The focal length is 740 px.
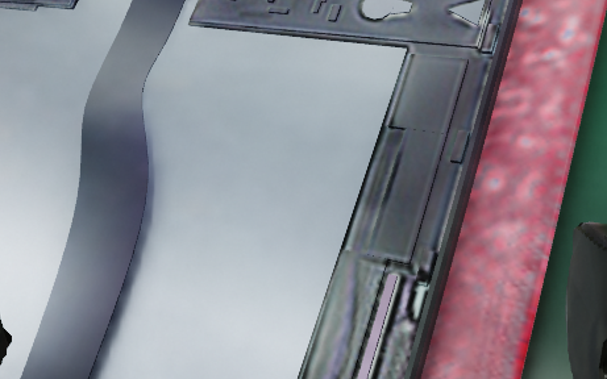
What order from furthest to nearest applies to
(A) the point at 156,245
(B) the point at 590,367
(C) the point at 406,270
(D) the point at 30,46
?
(D) the point at 30,46
(A) the point at 156,245
(C) the point at 406,270
(B) the point at 590,367

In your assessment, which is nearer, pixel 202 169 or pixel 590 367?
pixel 590 367

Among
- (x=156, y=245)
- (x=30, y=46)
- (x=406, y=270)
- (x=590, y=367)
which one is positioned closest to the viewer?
(x=590, y=367)

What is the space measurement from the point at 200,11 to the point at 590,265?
117 mm

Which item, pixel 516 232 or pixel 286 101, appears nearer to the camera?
pixel 516 232

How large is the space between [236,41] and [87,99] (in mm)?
37

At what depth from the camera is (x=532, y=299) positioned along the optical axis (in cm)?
12.3

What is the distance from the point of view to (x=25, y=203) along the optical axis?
0.542 ft

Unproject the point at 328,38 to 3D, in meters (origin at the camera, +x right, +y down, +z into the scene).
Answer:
(0.005, -0.031, 0.152)

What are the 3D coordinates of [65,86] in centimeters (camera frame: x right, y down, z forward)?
(-5.6, -2.4, 17.6)

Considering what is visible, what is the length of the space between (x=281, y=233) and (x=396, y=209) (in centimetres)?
2.3

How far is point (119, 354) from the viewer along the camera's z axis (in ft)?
0.46

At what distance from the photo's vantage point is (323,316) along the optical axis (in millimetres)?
128

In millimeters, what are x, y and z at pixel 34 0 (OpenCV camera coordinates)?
(-68, -48, 190)

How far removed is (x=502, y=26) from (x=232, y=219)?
2.49 inches

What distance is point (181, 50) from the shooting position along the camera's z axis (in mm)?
167

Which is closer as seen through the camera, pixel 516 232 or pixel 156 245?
pixel 516 232

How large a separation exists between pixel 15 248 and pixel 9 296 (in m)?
0.01

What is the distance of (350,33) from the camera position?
0.491 feet

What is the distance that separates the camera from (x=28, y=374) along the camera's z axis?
5.64 inches

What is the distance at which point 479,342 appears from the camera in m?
0.12

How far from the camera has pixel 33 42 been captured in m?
0.19

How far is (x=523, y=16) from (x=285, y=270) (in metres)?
0.07
